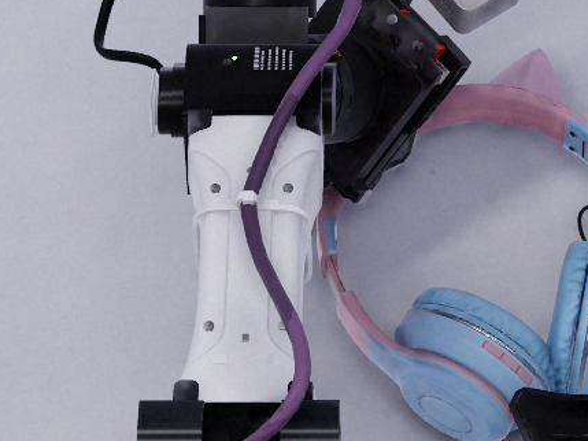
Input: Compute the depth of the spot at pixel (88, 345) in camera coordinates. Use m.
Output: 2.26 m
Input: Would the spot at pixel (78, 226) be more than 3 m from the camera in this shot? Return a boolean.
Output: false
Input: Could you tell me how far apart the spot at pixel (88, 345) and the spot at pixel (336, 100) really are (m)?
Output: 0.24 m
